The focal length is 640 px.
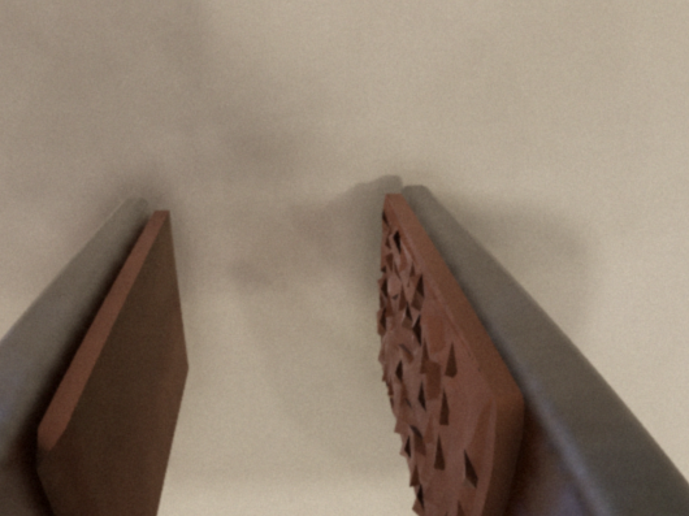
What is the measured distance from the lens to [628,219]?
0.330 feet

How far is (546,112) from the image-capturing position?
8.9 cm

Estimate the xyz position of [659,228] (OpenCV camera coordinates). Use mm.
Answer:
(55, -6, 102)

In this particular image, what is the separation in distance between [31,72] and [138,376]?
0.047 metres

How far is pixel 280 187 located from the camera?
9.2 cm

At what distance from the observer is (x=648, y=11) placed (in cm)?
8.0

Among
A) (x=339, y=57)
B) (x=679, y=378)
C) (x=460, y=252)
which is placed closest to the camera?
(x=460, y=252)

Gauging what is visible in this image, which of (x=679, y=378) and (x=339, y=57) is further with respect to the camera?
(x=679, y=378)

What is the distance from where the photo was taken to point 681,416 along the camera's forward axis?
134mm

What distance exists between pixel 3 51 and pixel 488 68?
0.066 meters

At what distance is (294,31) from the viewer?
7.9 centimetres

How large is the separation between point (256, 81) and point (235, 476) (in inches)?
3.37

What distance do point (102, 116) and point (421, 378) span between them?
0.182 feet

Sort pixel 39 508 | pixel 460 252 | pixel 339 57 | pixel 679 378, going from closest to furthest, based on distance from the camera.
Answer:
pixel 39 508, pixel 460 252, pixel 339 57, pixel 679 378

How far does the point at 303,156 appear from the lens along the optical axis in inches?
3.52

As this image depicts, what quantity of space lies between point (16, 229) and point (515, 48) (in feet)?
0.260

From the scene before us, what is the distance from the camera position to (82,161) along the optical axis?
86mm

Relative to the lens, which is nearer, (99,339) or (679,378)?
(99,339)

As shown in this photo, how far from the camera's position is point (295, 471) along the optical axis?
5.12 inches

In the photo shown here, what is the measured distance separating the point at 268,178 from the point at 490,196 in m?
0.034

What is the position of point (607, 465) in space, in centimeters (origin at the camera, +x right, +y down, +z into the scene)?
(1.5, 1.1, 3.2)

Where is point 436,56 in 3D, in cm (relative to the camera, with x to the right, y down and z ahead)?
(1.3, -2.7, 8.3)
